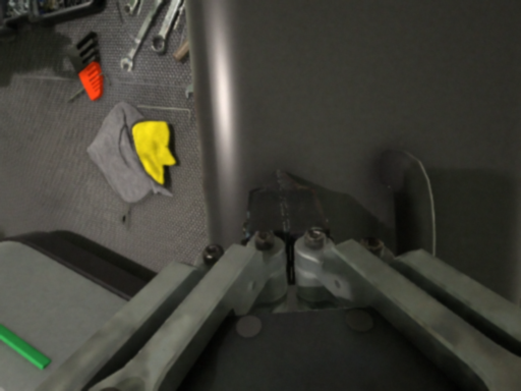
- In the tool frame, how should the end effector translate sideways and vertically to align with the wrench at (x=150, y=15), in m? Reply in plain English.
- The gripper should go 0.167 meters left and 0.090 meters up.
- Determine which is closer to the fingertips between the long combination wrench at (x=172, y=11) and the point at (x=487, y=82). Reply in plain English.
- It would be the point at (x=487, y=82).
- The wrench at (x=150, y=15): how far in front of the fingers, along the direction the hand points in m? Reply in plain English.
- The wrench at (x=150, y=15): 0.344 meters.
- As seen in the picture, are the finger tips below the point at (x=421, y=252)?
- No.
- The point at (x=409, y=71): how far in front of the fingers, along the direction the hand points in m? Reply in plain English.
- 0.023 meters along the approach axis.
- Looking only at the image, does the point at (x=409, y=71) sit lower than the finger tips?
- No.
